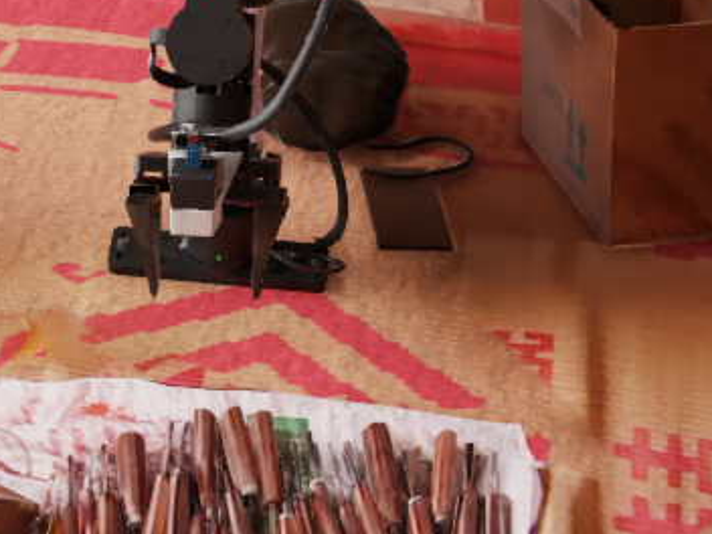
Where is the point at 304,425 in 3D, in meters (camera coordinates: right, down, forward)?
(-0.043, 0.130, 1.878)

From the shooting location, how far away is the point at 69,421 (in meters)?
1.842

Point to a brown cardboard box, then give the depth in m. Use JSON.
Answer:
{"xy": [674, 148], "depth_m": 2.130}

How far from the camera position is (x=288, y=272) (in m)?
2.062

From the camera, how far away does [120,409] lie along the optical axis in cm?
186.8

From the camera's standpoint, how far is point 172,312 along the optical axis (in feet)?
6.577

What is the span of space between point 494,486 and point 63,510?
1.127ft

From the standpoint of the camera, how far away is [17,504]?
5.574 feet

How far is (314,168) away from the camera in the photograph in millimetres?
2248

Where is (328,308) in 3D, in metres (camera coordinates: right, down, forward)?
(-0.024, 0.037, 2.037)

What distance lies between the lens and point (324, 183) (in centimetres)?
222.6

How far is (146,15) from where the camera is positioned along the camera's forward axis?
2502 mm

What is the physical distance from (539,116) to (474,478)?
21.81 inches
